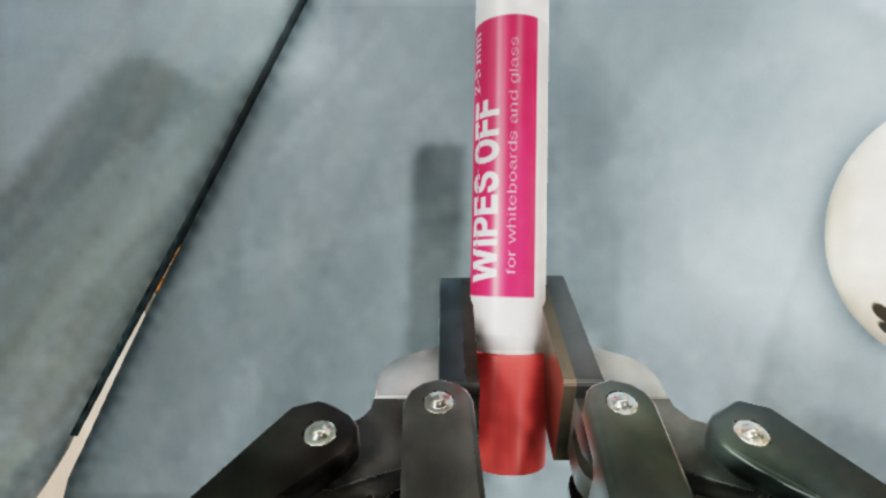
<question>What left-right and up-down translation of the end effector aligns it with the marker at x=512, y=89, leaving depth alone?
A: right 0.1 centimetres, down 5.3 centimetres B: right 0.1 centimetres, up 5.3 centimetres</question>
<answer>B</answer>
